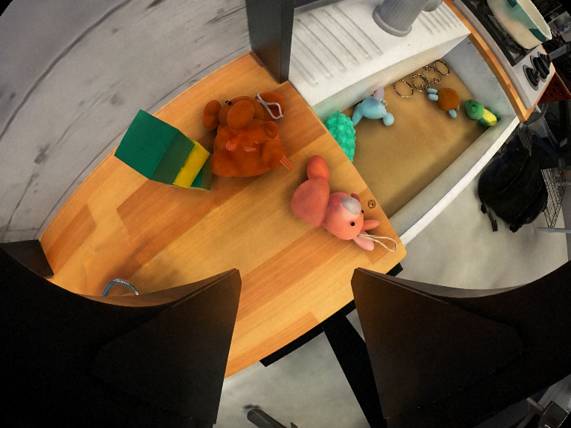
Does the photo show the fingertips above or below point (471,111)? Below.
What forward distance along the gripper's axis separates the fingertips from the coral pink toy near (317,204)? Roughly 5.8 cm.
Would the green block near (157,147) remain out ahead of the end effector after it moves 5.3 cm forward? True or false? False.
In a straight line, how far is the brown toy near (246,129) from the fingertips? Roughly 10.5 cm.
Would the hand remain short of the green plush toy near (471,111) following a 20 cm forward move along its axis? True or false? True.
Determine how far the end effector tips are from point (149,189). Roughly 15.8 cm.
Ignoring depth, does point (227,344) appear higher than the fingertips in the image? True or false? False.
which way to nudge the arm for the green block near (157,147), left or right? Left.
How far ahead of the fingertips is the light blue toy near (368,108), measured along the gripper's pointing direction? Roughly 23.1 cm.
